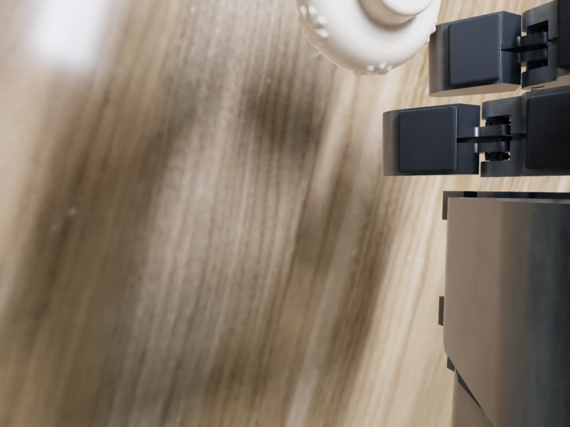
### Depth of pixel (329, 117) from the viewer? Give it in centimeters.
20.4 centimeters

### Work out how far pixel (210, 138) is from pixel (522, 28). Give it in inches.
4.9 inches

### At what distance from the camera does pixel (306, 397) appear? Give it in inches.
9.0 inches

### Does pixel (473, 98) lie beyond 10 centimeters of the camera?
yes

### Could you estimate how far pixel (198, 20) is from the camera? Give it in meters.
0.170 meters

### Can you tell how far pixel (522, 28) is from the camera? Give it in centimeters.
13.5 centimeters

